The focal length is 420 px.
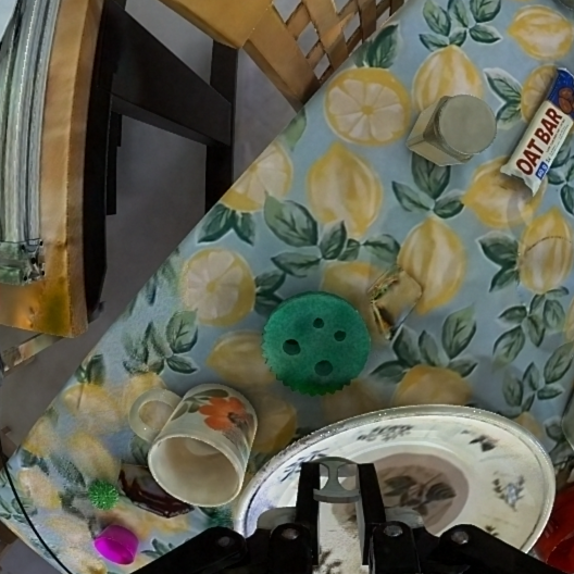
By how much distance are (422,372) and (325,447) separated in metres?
0.120

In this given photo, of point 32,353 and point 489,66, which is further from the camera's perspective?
point 32,353

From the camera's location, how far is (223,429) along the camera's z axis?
1.152ft

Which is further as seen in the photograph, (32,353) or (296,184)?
(32,353)

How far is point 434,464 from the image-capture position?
41.5 cm

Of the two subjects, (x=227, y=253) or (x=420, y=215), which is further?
(x=227, y=253)

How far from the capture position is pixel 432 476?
0.420 m

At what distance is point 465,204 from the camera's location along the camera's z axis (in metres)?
0.358

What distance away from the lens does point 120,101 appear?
45.1cm

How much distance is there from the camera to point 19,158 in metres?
0.307

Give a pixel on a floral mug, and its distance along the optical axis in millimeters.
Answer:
(197,453), 416 millimeters

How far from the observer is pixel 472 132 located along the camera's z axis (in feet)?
0.818

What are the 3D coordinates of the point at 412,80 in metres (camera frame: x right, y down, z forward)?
(0.115, -0.185, 0.338)

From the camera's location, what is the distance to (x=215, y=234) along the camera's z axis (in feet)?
1.275

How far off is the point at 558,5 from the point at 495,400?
428mm

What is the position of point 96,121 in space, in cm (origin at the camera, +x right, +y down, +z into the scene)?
(-20.8, -16.5, 39.2)

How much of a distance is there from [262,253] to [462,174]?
20.0 cm

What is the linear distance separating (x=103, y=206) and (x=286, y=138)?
223 millimetres
